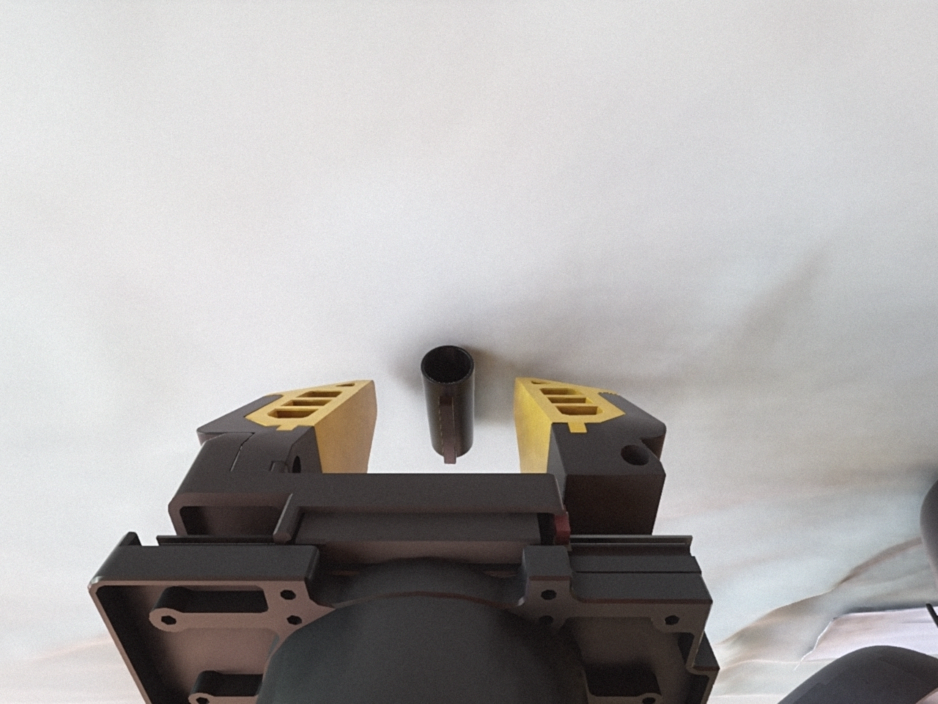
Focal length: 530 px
1. How wide does the hand have to open to take the black marker cap?
a. 1.6 cm
b. 16.2 cm
c. 3.5 cm
d. 7.5 cm
a. 1.6 cm
2. So how far away from us is the black marker cap in this picture?
a. 4.6 cm
b. 18.3 cm
c. 9.2 cm
d. 36.3 cm
b. 18.3 cm
